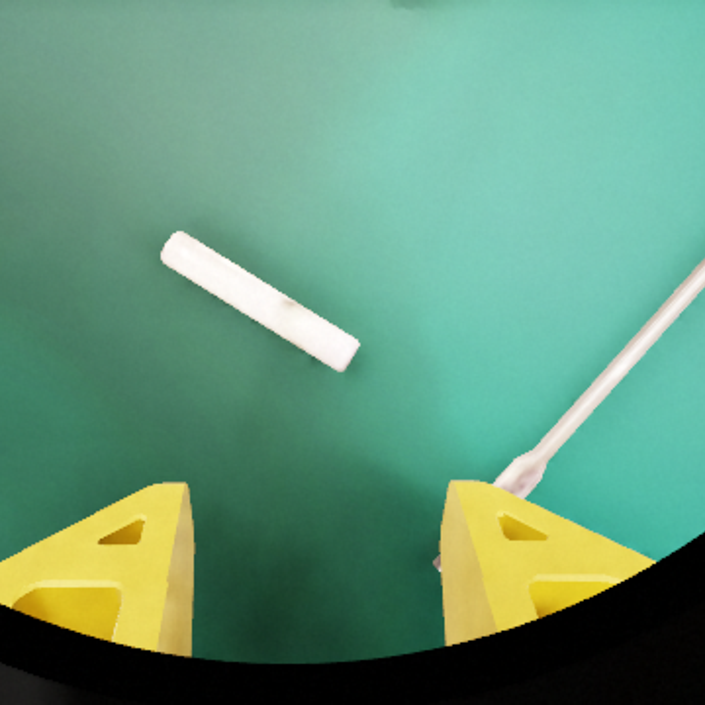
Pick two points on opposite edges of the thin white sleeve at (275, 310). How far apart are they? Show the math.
Physical span ≈ 3.3 cm
Endpoints: (166, 243), (352, 358)
Span in the image = √((352 - 166)² + (358 - 243)²) = 219 px
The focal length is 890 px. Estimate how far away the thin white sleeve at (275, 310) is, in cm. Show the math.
Distance = focal length · physical span / span in the image = 890 · 3.3 / 219 = 13.4 cm
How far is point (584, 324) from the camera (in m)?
0.137
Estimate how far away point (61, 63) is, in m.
0.140
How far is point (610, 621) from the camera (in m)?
0.017
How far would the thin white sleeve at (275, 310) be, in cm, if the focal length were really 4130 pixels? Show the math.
Distance = focal length · physical span / span in the image = 4130 · 3.3 / 219 = 62.2 cm
